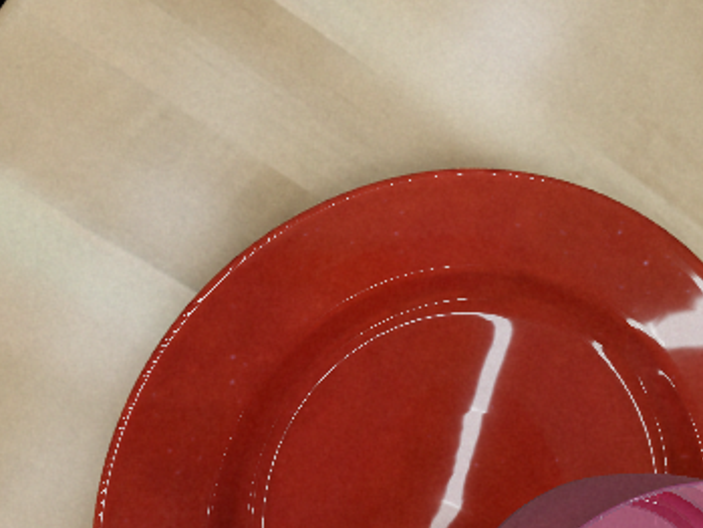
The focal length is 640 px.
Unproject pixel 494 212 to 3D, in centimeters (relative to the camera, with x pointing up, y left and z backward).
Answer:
(1.8, -5.2, -22.5)

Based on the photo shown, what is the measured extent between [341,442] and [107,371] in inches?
3.36

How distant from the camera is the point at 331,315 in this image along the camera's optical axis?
226mm

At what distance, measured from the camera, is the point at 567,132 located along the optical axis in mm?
253

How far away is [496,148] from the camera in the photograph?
0.25 meters

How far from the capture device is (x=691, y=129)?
0.26 m

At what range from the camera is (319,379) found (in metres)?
0.24

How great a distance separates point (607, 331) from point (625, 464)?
57mm

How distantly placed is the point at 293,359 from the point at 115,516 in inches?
2.88

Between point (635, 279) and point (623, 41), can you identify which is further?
point (623, 41)

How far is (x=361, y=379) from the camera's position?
237 mm

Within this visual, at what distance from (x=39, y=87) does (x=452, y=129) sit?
145 mm

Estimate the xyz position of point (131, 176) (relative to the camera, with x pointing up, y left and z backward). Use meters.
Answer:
(0.030, 0.075, -0.239)

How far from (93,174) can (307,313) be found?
0.09 m

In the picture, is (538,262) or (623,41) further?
(623,41)

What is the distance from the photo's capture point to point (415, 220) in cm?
22.3

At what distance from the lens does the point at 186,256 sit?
0.784 feet

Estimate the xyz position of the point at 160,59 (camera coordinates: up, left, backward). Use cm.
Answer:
(7.1, 6.6, -24.1)

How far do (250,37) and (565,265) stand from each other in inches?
5.58

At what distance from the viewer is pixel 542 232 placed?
22.8 centimetres
